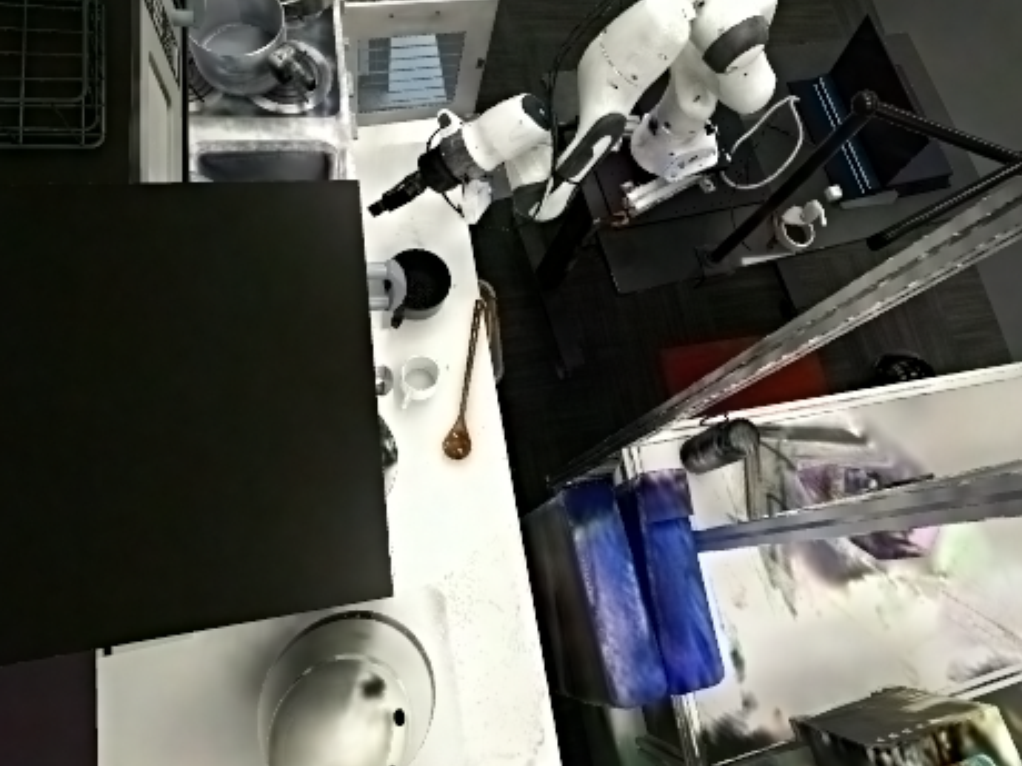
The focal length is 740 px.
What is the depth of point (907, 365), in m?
2.563
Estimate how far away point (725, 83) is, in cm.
139.4
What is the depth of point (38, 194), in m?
0.499
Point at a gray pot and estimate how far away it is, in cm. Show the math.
Position in the image: (263, 61)
Endpoints: (196, 62), (284, 23)
Size in pixels = sqrt((284 - 196)^2 + (62 - 23)^2) = 96 px
Real size: about 12.4 cm
Depth = focal length * real size / size in pixels = 740 * 12.4 / 96 = 95.6 cm
